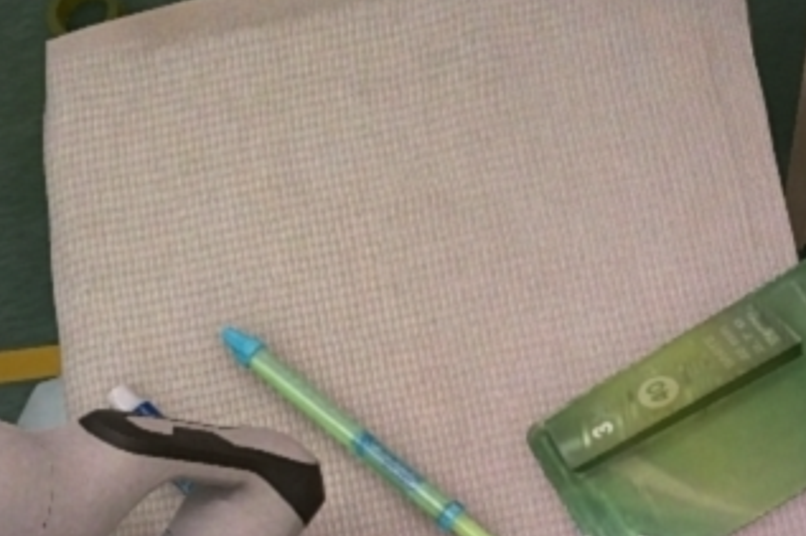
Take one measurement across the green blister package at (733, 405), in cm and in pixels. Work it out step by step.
True size ~ 18.5 cm
Edges: (688, 330), (790, 500)
Size in the image = sqrt((790 - 688)**2 + (500 - 330)**2) = 198 px
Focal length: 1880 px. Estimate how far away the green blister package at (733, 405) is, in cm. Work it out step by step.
Distance = focal length * true size / size in the image = 1880 * 18.5 / 198 = 175.7 cm
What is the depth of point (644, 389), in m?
1.760
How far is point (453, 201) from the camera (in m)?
1.896
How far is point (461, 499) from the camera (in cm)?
180.4
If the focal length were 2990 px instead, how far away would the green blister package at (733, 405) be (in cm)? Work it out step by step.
Distance = focal length * true size / size in the image = 2990 * 18.5 / 198 = 279.4 cm
